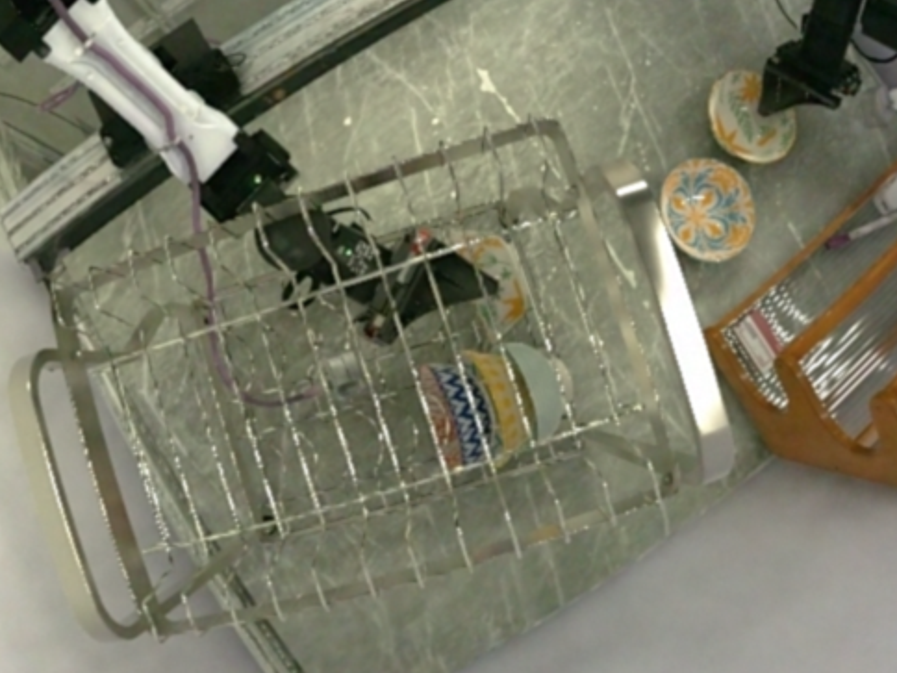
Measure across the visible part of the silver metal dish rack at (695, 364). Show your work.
Real size ≈ 25.5 cm
Opposite edges: (296, 196), (423, 587)
Apparent size = √((423 - 296)² + (587 - 196)²) = 411 px
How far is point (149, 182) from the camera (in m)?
0.82
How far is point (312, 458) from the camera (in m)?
0.76
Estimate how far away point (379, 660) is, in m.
0.72
